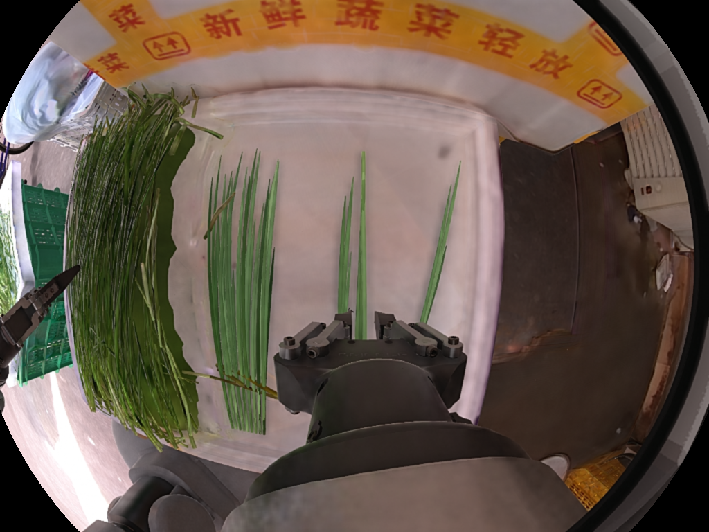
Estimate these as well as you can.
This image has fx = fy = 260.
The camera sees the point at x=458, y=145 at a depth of 259 mm.
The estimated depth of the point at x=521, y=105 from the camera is 200 mm.
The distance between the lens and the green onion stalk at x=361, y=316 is 257 mm.
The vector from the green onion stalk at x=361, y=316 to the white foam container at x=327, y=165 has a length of 156 mm.
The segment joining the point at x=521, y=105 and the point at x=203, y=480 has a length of 804 mm.
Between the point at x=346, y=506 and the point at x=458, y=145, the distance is 310 mm.
